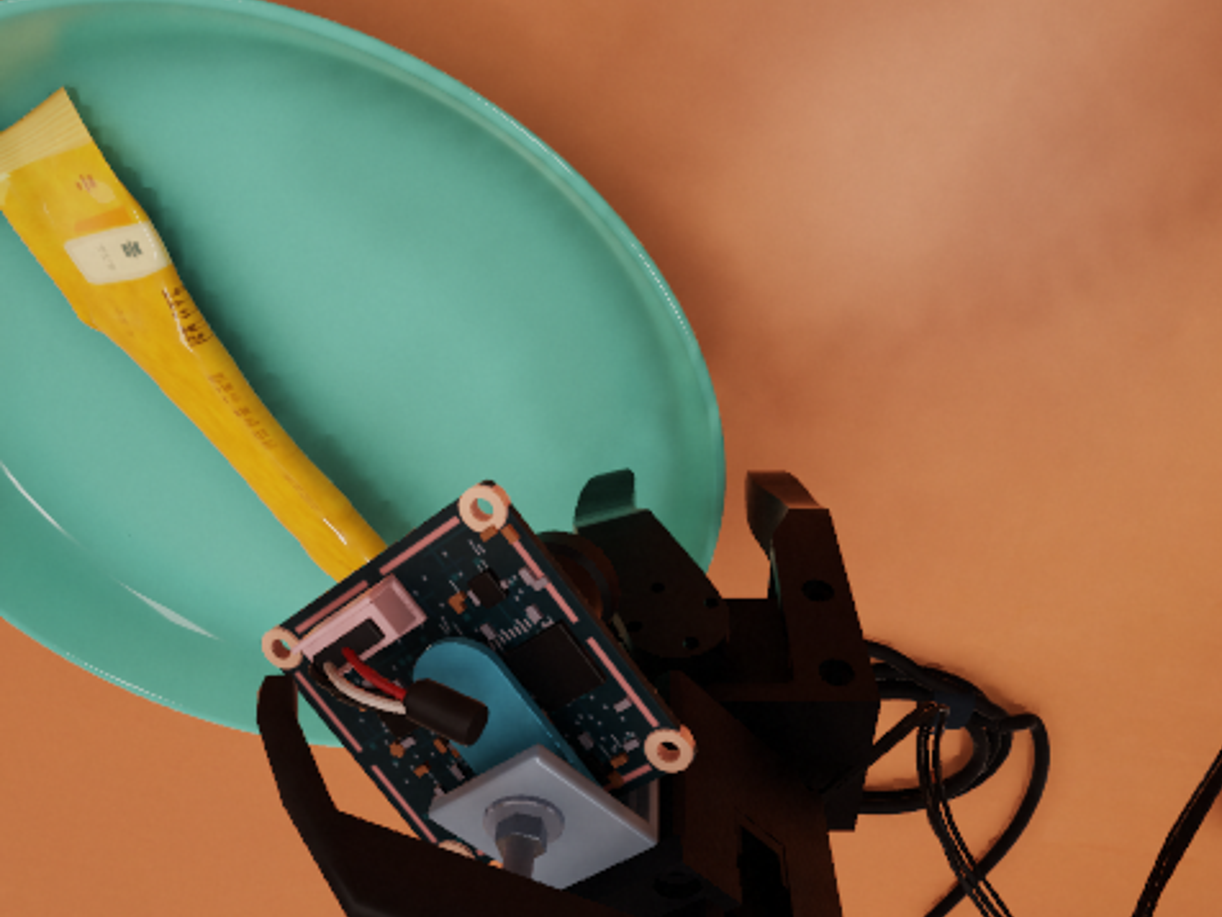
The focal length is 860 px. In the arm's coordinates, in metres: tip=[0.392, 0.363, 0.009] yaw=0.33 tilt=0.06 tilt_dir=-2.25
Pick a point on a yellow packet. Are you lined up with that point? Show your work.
Yellow packet: pixel (91, 263)
Where the gripper would land: (677, 451)
Error right in the image: about -0.112 m
Error up in the image: about 0.045 m
Image right, in the arm's axes = (cos(yaw), sin(yaw)) = (cos(0.33), sin(0.33)) = (0.946, 0.324)
Image up, in the arm's axes = (-sin(yaw), cos(yaw)) = (-0.324, 0.946)
Move = error right * image right + error up * image up = -0.112 * (0.946, 0.324) + 0.045 * (-0.324, 0.946) = (-0.121, 0.006) m
Goal = tip + move = (0.392, 0.363) + (-0.121, 0.006) = (0.271, 0.369) m
Distance to move = sqrt((-0.121)^2 + 0.006^2) = 0.121 m
Lined up (within 0.02 m)? 0.121 >= 0.02, so no
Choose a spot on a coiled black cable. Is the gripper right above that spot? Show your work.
Coiled black cable: pixel (997, 735)
Where the gripper would land: (677, 451)
Error right in the image: about 0.105 m
Error up in the image: about -0.129 m
Image right, in the arm's axes = (cos(yaw), sin(yaw)) = (cos(0.33), sin(0.33)) = (0.946, 0.324)
Image up, in the arm's axes = (-sin(yaw), cos(yaw)) = (-0.324, 0.946)
Move = error right * image right + error up * image up = 0.105 * (0.946, 0.324) + (-0.129) * (-0.324, 0.946) = (0.141, -0.088) m
Goal = tip + move = (0.392, 0.363) + (0.141, -0.088) = (0.533, 0.275) m
Distance to move = sqrt(0.141^2 + (-0.088)^2) = 0.166 m
Lined up (within 0.02 m)? 0.166 >= 0.02, so no
